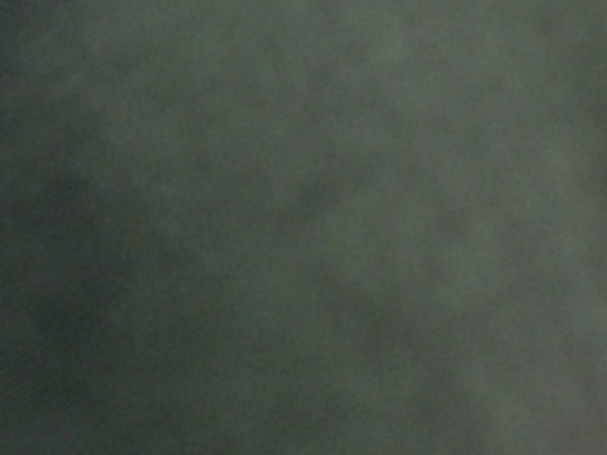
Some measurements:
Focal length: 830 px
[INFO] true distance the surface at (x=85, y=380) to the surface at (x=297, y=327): 6.6cm.
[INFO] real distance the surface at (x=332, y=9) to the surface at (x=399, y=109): 3.9cm.
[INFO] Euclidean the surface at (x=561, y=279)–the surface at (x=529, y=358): 2.6cm.
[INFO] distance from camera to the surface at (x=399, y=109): 25.7cm.
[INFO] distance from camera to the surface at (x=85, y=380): 25.8cm.
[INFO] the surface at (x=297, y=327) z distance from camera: 25.4cm.
